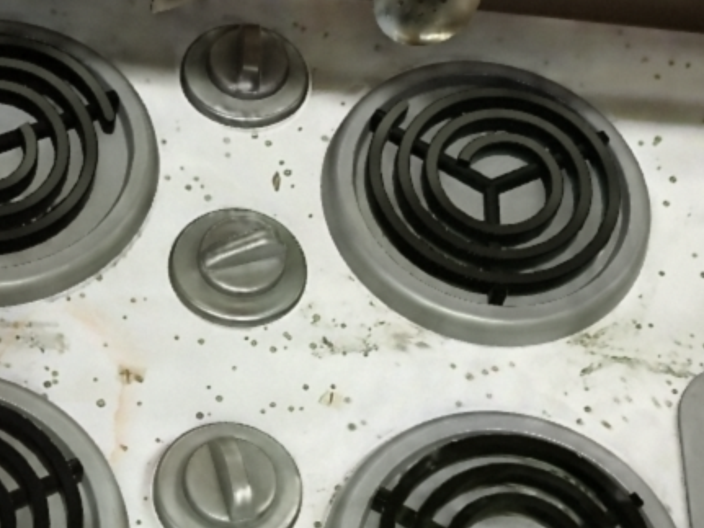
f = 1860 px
[request] How far into the scene is the hob knob at (213, 474), counting from the camera? (in m) No need to be exact. Answer in a sentence.
[reply] The hob knob at (213, 474) sits about 0.66 m away.
[request] How long would a straight line from the hob knob at (213, 474) to the hanging strainer utensil at (446, 23) be? (in m) No need to be exact. Tell me briefly.
[reply] Approximately 0.20 m.
[request] How far into the scene is pixel (5, 43), counting from the camera? (in m) No need to be exact. Tell me briefly.
[reply] Approximately 0.74 m.
[request] does pixel (162, 98) exceed 1.8 m in distance from the camera
Reply YES or NO.
[reply] NO
[request] If you measured straight from pixel (492, 345) to pixel (353, 509) with a ruler, what would you get? (in m) No need to be exact. Tell me briefly.
[reply] Straight line: 0.10 m.
[request] What's the length of the vector from pixel (456, 313) to pixel (162, 98)? (in m) No need to be exact. Tell me briefly.
[reply] Somewhere around 0.15 m.
[request] In three-dimensional space, how far apart are pixel (5, 43) and pixel (485, 375)? (in m) No need to be exact. Tell me briefly.
[reply] Straight line: 0.23 m.
[request] What's the z-distance of the hanging strainer utensil at (446, 23) from the camera? (in m) No need to be exact. Answer in a sentence.
[reply] I'd say 0.73 m.
